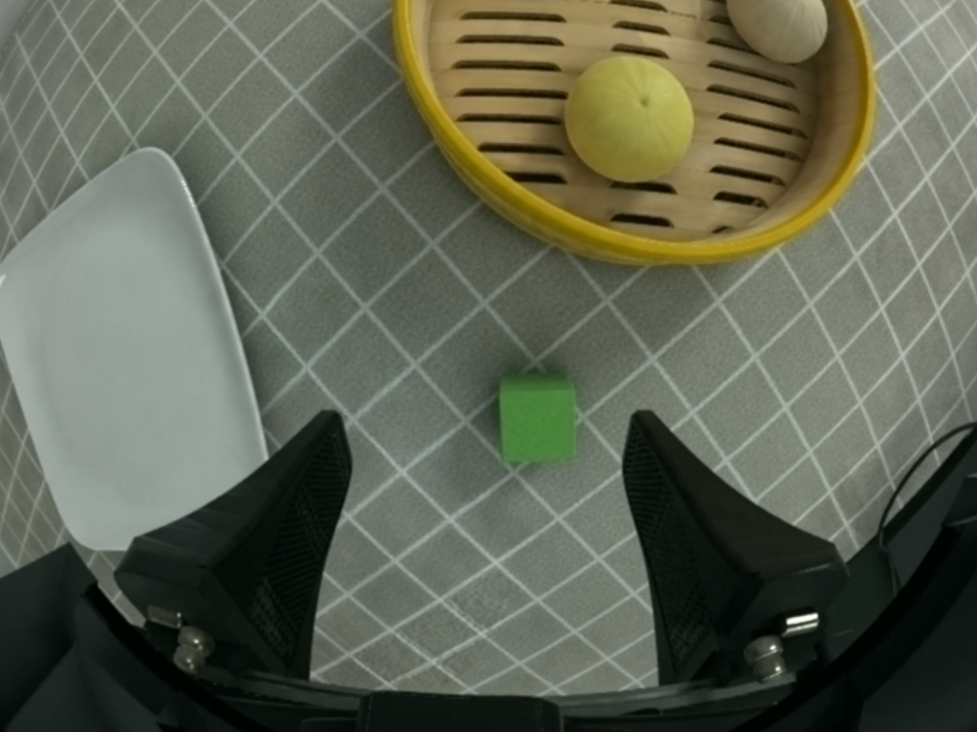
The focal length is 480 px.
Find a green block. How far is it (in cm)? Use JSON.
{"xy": [525, 431], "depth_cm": 21.2}
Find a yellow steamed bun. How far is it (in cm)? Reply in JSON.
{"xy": [632, 110], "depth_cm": 15.3}
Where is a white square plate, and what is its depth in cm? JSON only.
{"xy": [153, 326], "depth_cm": 23.1}
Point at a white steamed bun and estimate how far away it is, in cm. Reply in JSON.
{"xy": [799, 16], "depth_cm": 14.0}
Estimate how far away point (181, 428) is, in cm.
24.5
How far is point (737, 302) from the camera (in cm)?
23.0
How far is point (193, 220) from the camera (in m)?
0.208
